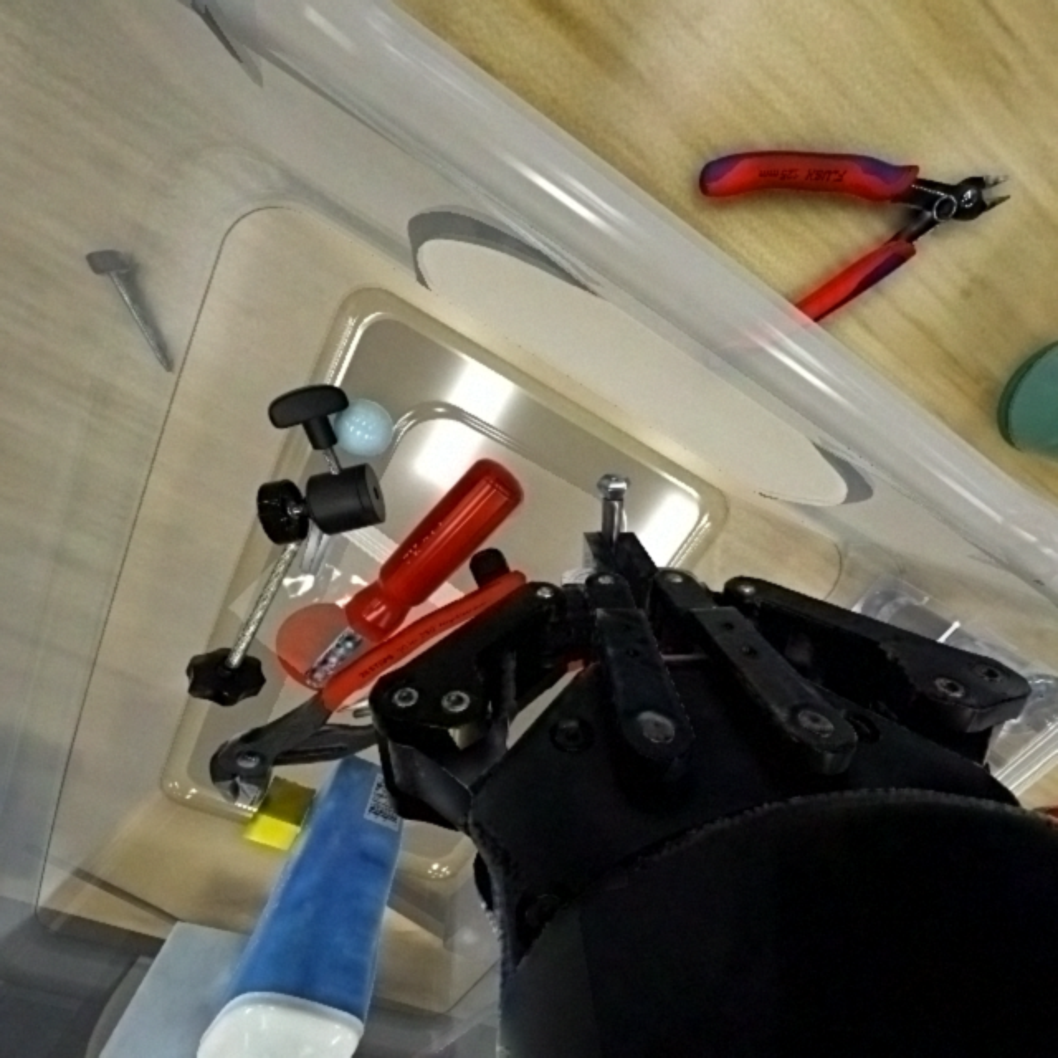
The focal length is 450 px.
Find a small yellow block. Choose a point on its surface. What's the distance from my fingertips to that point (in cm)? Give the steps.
Where the fingertips would meet: at (608, 557), depth ≈ 17.3 cm
Small yellow block: at (286, 809), depth ≈ 27.3 cm
Ahead = object depth - fingertip depth = 27.3 - 17.3 = 10.0 cm
Right of the fingertips ≈ -17.9 cm
Down from the fingertips ≈ 16.1 cm
Distance = sqrt(ahead^2 + right^2 + down^2) = sqrt(10.0^2 + (-17.9)^2 + 16.1^2) = 26.1 cm
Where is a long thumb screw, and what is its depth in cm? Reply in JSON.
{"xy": [210, 670], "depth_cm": 23.0}
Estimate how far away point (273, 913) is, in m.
0.206
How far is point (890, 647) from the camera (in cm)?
9.5
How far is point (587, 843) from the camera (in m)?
0.061
